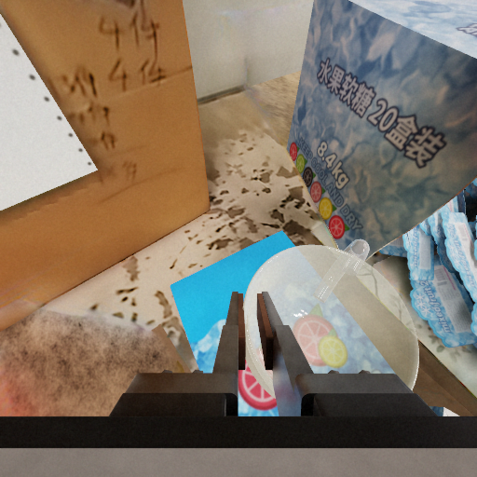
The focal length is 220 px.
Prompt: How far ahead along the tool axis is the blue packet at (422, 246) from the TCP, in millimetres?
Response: 240 mm.

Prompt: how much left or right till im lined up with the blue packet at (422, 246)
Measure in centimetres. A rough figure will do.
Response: 30 cm to the right.

